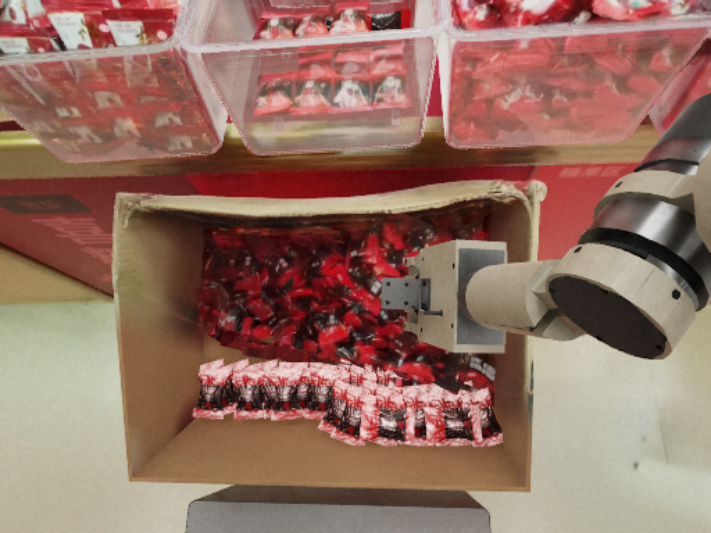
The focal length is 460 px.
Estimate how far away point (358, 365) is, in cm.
62.6
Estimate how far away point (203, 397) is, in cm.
59.7
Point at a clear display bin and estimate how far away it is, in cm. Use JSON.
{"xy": [514, 108], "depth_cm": 38.2}
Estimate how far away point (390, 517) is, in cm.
74.0
